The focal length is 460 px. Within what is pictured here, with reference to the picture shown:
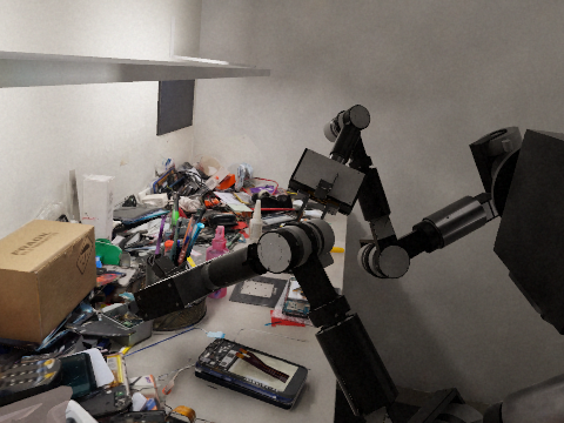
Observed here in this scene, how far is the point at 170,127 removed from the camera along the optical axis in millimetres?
1485

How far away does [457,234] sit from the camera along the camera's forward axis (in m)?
1.12

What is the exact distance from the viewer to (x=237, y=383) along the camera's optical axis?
0.68m

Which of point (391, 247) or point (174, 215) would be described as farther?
point (391, 247)

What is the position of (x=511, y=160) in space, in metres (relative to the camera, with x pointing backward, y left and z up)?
(-0.934, -0.459, 0.102)

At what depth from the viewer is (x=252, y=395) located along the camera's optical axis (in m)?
0.68

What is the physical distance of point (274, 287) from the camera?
1017mm

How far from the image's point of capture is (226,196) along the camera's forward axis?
4.760ft

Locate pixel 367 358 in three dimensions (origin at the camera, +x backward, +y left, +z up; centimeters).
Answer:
(-57.0, -10.4, -18.1)

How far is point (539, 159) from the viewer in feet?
2.65

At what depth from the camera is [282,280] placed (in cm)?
105.5

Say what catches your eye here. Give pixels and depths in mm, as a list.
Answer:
- white box (92,205): 985 mm
- brown cardboard box (15,266): 615 mm

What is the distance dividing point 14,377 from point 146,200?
79.8 cm

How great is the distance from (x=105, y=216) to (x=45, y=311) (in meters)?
0.38

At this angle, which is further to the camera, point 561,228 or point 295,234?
point 561,228

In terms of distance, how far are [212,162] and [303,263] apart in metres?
1.15

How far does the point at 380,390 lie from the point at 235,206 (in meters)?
0.91

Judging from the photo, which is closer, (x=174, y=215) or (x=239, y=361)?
(x=239, y=361)
